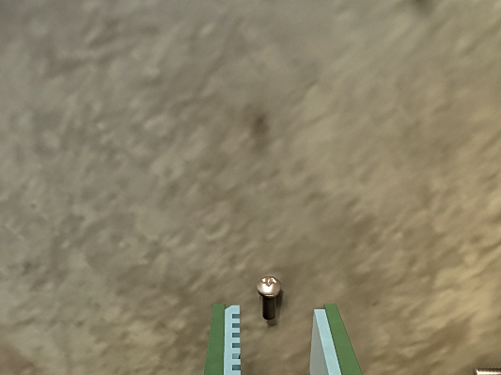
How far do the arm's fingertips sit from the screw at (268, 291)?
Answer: Close to 22 mm.
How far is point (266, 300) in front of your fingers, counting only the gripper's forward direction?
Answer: 24 mm ahead.
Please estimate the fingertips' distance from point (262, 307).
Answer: roughly 28 mm
